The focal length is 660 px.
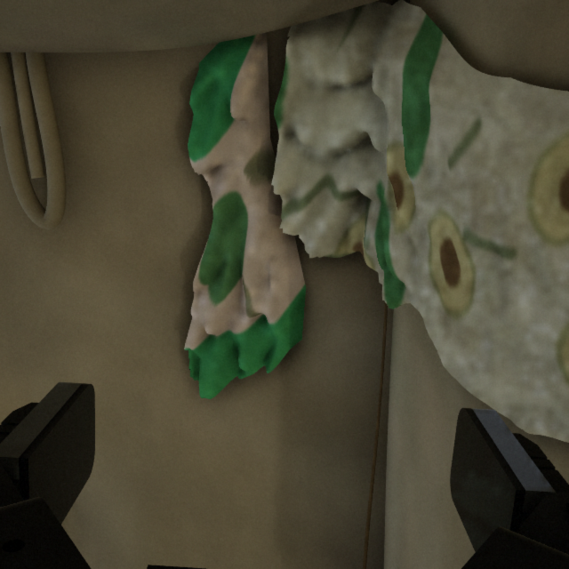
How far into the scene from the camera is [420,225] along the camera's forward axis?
0.290 metres

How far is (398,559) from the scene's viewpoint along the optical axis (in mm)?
385

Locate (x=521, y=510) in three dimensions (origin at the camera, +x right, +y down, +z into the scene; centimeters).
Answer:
(4.0, 3.8, 11.0)

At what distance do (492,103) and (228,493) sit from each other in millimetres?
323

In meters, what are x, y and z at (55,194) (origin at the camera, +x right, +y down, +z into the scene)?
(-0.147, -0.058, 0.424)

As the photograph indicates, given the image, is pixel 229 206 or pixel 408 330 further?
pixel 229 206

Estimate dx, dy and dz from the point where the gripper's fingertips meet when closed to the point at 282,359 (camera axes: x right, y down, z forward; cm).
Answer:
(0.1, 1.5, 26.5)

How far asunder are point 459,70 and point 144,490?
0.361m

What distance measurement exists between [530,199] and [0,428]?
175 millimetres

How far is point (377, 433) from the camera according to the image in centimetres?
40.8

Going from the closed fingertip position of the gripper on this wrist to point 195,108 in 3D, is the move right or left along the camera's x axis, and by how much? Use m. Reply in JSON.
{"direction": "left", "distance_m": 0.050}

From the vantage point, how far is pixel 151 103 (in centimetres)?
40.7

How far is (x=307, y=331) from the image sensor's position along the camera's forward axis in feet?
1.339

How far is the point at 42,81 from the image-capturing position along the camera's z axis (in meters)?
0.414

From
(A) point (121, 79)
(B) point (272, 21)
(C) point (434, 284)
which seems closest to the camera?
(C) point (434, 284)

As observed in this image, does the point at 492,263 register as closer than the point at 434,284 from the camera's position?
Yes

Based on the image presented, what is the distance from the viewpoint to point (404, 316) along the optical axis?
362 mm

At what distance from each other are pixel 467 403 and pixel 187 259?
0.211m

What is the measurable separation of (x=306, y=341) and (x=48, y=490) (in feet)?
0.968

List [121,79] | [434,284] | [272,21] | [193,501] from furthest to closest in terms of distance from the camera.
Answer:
[193,501] → [121,79] → [272,21] → [434,284]

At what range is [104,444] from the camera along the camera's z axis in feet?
1.560

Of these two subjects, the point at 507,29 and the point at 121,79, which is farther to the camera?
the point at 121,79

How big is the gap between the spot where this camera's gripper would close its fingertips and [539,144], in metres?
0.132

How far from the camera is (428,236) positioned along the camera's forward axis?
0.284 m

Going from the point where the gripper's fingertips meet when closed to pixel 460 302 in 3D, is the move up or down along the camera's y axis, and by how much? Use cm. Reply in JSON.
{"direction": "up", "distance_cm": 2.6}

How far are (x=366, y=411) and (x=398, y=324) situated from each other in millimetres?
67

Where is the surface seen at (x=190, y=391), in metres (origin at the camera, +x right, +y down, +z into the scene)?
(-0.063, 0.072, 0.441)
